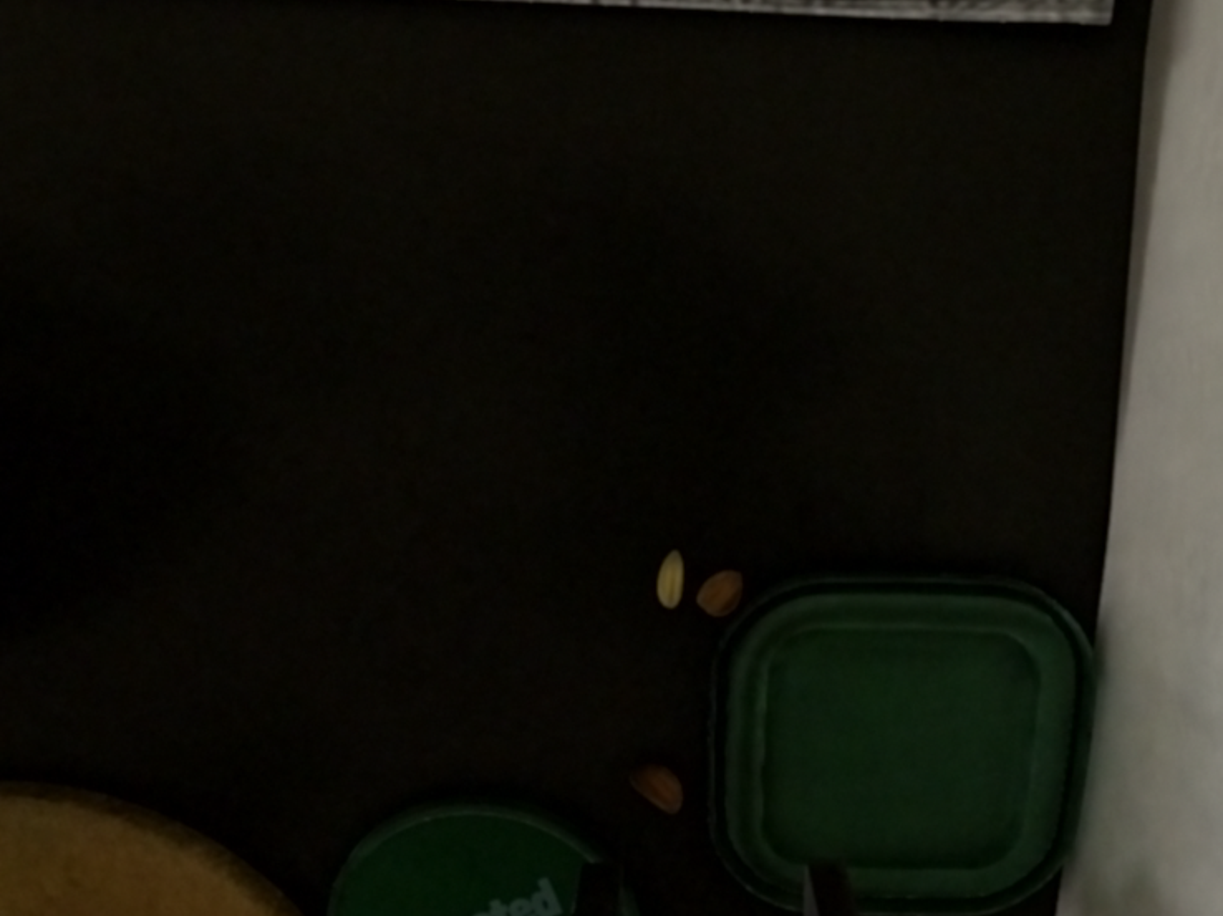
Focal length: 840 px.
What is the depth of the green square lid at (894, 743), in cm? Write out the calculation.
Real size ≈ 9.7 cm
Edges: (709, 743), (1092, 743)
Apparent size = 1092 − 709 = 383 px
Depth = focal length × real size ÷ apparent size = 840 × 9.7 ÷ 383 = 21.3 cm
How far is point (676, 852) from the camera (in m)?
0.231
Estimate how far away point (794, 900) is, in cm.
22.8
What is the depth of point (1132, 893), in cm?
19.1
